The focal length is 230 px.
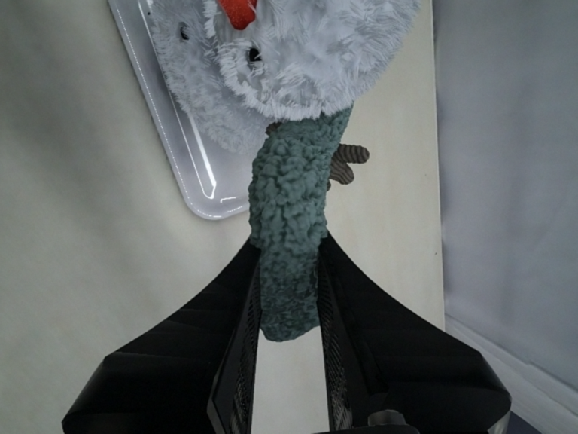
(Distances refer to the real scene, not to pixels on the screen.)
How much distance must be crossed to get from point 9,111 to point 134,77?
0.299 feet

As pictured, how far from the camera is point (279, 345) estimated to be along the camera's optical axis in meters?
0.342

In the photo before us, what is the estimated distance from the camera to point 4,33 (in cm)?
16.4

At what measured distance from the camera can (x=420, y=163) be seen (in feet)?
1.365

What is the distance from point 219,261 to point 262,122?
6.80 inches

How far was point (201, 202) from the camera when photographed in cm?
24.4

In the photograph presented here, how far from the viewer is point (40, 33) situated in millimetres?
171

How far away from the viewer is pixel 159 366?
0.125ft

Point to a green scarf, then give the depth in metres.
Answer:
(283, 166), 0.087 metres

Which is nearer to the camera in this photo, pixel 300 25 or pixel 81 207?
pixel 300 25

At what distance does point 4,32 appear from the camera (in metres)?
0.164

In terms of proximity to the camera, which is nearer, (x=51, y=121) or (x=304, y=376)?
(x=51, y=121)

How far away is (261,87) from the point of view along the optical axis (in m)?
0.112

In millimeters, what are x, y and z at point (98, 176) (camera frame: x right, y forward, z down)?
(-170, 204, -36)

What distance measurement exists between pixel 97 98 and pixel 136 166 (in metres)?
0.060

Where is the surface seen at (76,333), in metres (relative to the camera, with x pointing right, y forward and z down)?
(-0.204, 0.219, 0.112)

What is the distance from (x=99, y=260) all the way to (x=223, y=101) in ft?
0.626

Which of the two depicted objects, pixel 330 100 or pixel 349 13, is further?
pixel 330 100
